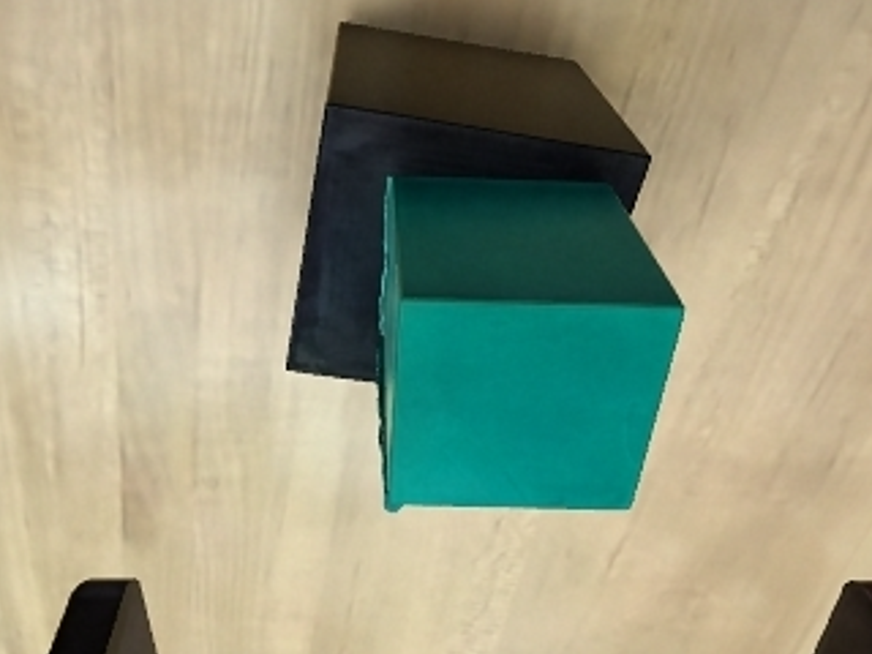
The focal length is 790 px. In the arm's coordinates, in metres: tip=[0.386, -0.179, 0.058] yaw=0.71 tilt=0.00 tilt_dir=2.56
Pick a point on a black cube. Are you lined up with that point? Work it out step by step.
Black cube: at (456, 132)
Spot straight below the gripper: (459, 423)
Error right in the picture ≈ 0.002 m
Error up in the picture ≈ 0.034 m
Picture right, in the arm's axes = (cos(yaw), sin(yaw)) = (cos(0.71), sin(0.71)) = (0.758, 0.652)
Picture up, in the arm's axes = (-sin(yaw), cos(yaw)) = (-0.652, 0.758)
Move = error right * picture right + error up * picture up = 0.002 * (0.758, 0.652) + 0.034 * (-0.652, 0.758) = (-0.021, 0.027) m
Goal = tip + move = (0.386, -0.179) + (-0.021, 0.027) = (0.365, -0.152) m
Distance to move = sqrt((-0.021)^2 + 0.027^2) = 0.034 m
Lined up (within 0.02 m)? 0.034 >= 0.02, so no
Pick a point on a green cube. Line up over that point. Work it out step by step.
Green cube: at (489, 325)
Spot straight below the gripper: (459, 423)
Error right in the picture ≈ 0.003 m
Error up in the picture ≈ 0.019 m
Picture right, in the arm's axes = (cos(yaw), sin(yaw)) = (cos(0.71), sin(0.71)) = (0.758, 0.652)
Picture up, in the arm's axes = (-sin(yaw), cos(yaw)) = (-0.652, 0.758)
Move = error right * picture right + error up * picture up = 0.003 * (0.758, 0.652) + 0.019 * (-0.652, 0.758) = (-0.010, 0.016) m
Goal = tip + move = (0.386, -0.179) + (-0.010, 0.016) = (0.376, -0.163) m
Distance to move = sqrt((-0.010)^2 + 0.016^2) = 0.019 m
Lined up to begin with (within 0.02 m)? 0.019 < 0.02, so yes
